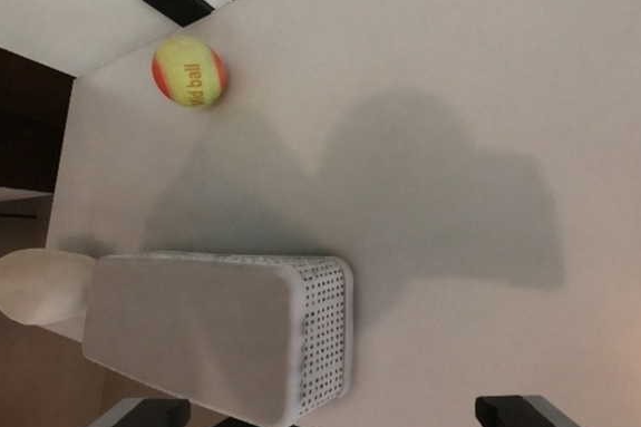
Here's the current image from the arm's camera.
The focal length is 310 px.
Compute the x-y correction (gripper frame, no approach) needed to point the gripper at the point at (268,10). The alignment correction needed for the point at (268,10) in the gripper's frame is 2.7 inches to the left and 10.6 inches up.
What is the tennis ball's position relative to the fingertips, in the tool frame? Go 5.1 inches to the left, 7.4 inches up and 7.3 inches forward.
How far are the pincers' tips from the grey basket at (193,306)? It's 6.6 inches.
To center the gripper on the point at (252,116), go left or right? Left, as far as I can tell.
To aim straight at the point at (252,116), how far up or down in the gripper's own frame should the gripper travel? Estimate: 6.2 inches up.
